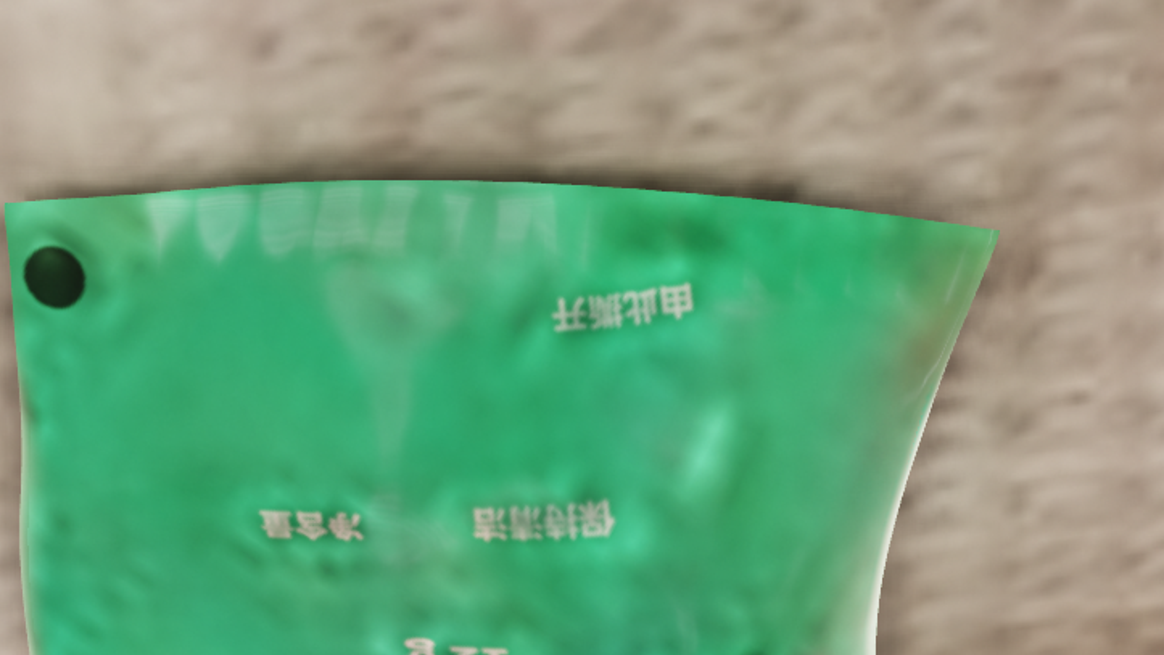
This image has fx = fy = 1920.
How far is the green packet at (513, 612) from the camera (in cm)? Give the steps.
Actual span: about 7.9 cm
Edge pixels: (24, 612), (877, 612)
Span in pixels = 877 - 24 = 853 px
Depth = focal length * actual span / span in pixels = 1920 * 7.9 / 853 = 17.8 cm
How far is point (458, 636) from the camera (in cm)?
16.7
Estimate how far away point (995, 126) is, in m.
0.171
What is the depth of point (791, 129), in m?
0.171
